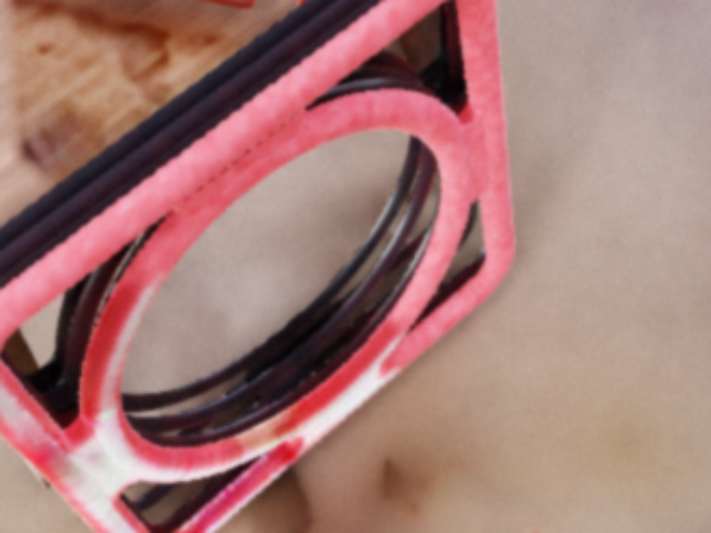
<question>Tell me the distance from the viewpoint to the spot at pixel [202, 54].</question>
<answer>around 0.603 m</answer>
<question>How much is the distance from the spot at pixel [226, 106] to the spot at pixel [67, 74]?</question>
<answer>around 0.080 m</answer>
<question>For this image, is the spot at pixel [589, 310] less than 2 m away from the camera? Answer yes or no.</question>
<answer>yes</answer>
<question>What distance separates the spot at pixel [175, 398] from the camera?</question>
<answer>around 0.785 m</answer>
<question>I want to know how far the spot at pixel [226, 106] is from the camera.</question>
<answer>around 0.588 m</answer>
